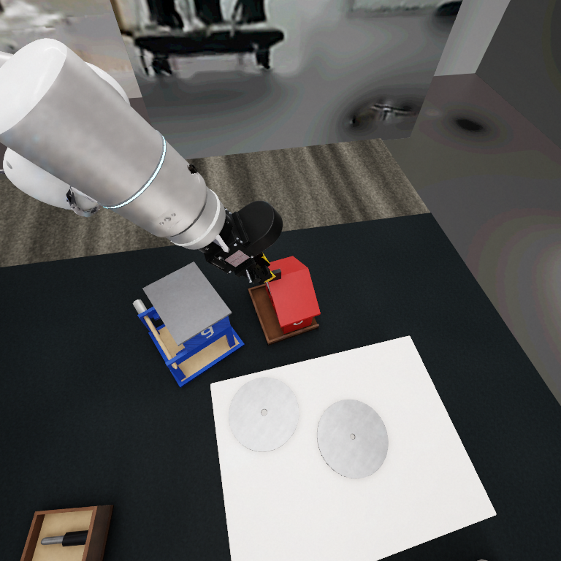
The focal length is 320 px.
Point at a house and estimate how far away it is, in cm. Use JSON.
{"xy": [283, 304], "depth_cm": 64.9}
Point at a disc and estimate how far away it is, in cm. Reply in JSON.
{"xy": [362, 421], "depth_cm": 50.4}
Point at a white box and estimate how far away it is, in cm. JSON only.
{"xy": [431, 456], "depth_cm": 48.7}
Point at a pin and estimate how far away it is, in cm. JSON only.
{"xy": [79, 537], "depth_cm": 50.5}
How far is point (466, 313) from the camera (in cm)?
79.8
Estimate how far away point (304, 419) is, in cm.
50.5
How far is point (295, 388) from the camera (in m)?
0.530
